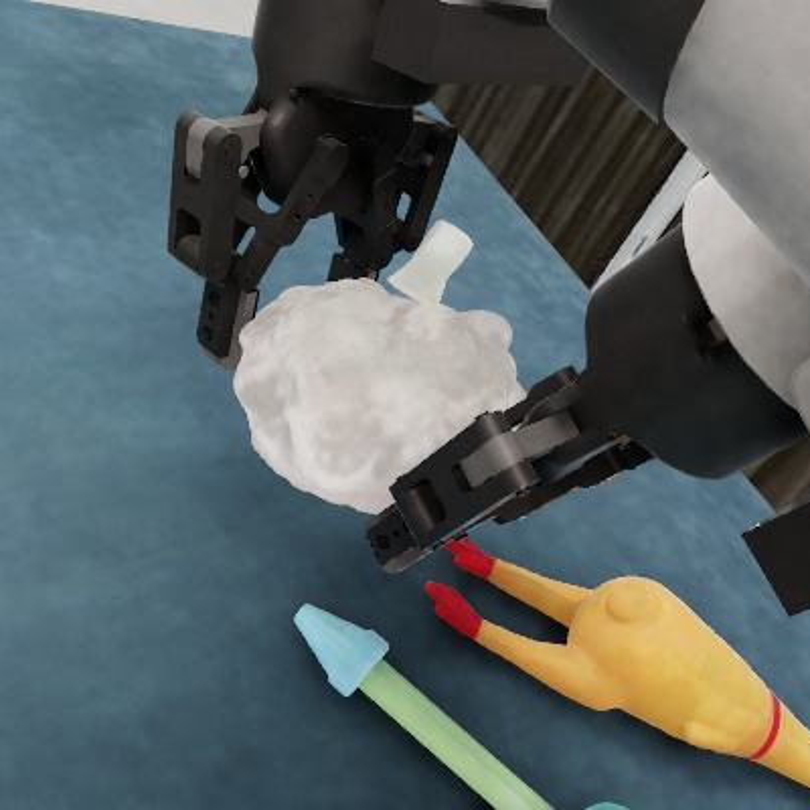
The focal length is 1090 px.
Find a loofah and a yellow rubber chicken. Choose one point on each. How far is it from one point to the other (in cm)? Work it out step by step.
Loofah: at (353, 408), depth ≈ 38.9 cm
Yellow rubber chicken: at (630, 632), depth ≈ 53.8 cm
Offset across the image ≈ 17.4 cm
Depth offset = 53.8 - 38.9 = 14.9 cm
Straight-line distance = √(offset across the image² + depth offset²) = √(17.4² + 14.9²) = 22.9 cm
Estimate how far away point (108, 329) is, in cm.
61.8
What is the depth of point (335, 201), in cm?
44.4
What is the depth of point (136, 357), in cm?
61.1
